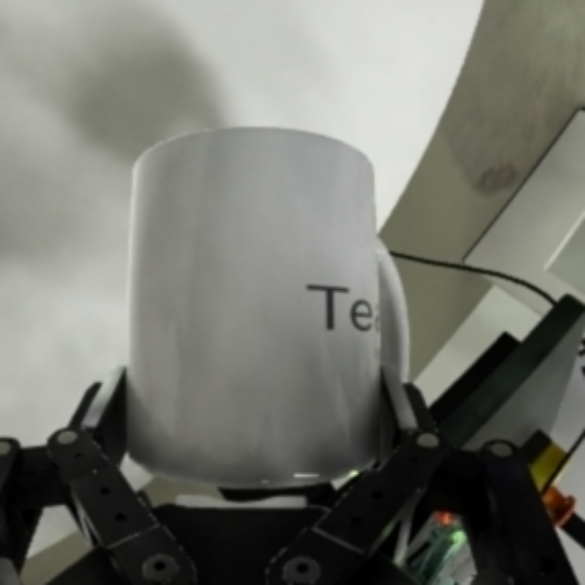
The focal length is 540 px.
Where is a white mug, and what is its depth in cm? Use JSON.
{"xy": [256, 352], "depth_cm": 13.3}
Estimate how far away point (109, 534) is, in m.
0.097
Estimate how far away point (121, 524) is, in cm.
10.0
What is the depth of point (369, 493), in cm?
10.9
